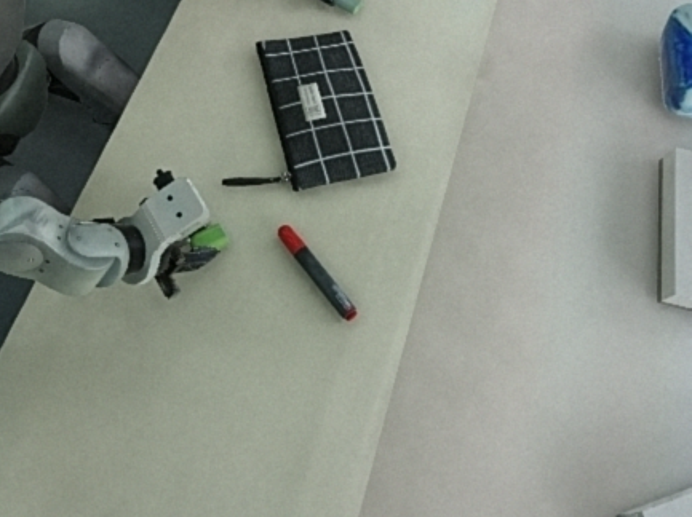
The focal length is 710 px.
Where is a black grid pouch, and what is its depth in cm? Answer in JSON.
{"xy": [309, 114], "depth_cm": 84.3}
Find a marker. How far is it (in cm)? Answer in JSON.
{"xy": [331, 284], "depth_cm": 75.2}
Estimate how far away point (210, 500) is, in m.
0.671
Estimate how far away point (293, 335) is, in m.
0.745
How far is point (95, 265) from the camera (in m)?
0.619
